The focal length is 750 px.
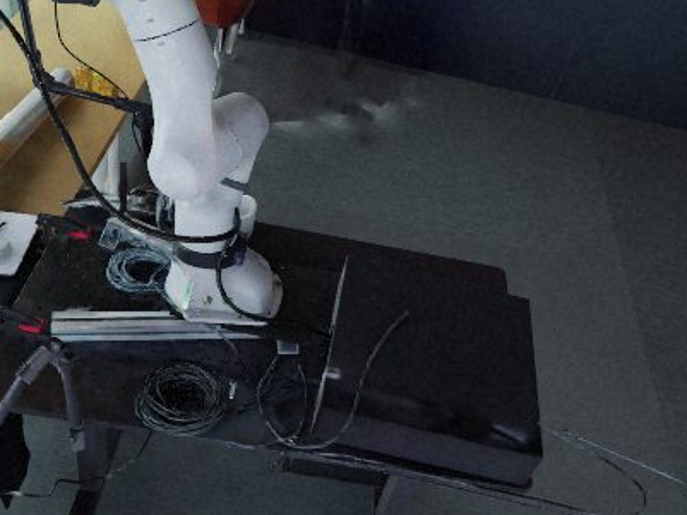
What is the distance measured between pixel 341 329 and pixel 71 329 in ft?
1.590

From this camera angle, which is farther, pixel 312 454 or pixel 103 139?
pixel 103 139

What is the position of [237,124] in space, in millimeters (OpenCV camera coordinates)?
(-172, -216, 1223)

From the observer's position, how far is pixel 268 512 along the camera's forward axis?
2.050 meters

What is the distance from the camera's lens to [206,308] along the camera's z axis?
140.9cm

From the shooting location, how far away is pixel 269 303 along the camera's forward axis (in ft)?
4.755

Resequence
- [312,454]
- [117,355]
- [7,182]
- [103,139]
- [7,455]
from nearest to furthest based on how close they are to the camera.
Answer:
1. [312,454]
2. [117,355]
3. [7,455]
4. [7,182]
5. [103,139]

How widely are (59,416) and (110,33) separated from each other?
4.974 ft

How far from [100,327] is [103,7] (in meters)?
1.540

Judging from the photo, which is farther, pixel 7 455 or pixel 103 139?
pixel 103 139

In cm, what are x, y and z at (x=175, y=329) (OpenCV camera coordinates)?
(-31.1, 13.4, 139.3)

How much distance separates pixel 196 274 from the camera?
4.453 ft

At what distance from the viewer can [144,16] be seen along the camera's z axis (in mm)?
1092

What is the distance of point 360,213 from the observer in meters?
3.098

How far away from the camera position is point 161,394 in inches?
52.45

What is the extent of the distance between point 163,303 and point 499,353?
661mm

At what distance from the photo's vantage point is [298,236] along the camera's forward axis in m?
1.717
